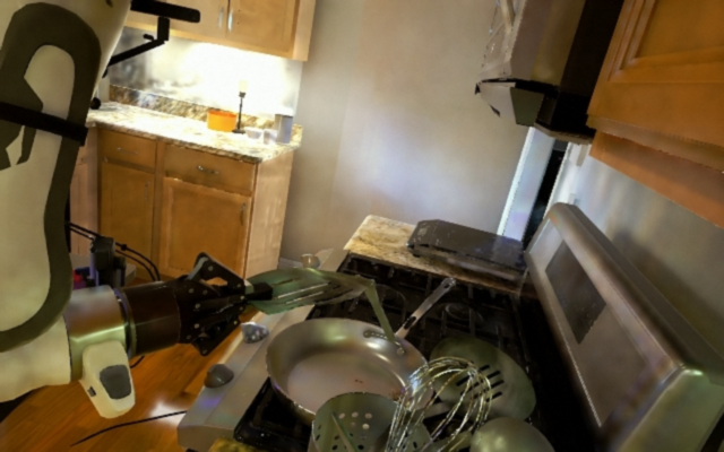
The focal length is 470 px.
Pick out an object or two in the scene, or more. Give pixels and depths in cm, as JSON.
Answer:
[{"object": "stove grate", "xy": [425, 319], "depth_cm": 105.6}, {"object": "metal whisk", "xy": [470, 365], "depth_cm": 46.5}, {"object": "slotted spatula", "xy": [359, 284], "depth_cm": 67.6}, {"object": "portable induction cooktop", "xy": [470, 240], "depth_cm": 150.2}, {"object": "stove knob", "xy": [250, 333], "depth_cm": 88.9}]

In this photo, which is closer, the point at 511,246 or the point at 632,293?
the point at 632,293

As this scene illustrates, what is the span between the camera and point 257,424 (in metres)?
0.680

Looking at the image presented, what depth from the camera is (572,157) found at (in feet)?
5.333

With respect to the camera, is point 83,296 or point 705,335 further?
point 705,335

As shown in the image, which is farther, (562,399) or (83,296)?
(562,399)

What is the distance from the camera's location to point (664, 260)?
0.890 m

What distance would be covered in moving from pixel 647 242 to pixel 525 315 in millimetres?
339

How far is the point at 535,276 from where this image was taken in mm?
1088

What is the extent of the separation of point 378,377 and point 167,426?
1.363 m

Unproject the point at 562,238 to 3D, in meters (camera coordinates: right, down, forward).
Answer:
(0.435, 0.028, 1.028)

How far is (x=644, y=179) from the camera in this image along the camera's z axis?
32.5 centimetres

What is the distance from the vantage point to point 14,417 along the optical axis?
1.718 m

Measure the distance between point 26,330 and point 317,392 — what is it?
18.69 inches

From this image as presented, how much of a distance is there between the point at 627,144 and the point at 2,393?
55.5 centimetres

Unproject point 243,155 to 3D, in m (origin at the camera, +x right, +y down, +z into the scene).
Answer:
(-0.573, -0.343, 2.299)

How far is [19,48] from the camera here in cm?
33.6

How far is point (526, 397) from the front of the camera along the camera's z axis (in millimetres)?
516
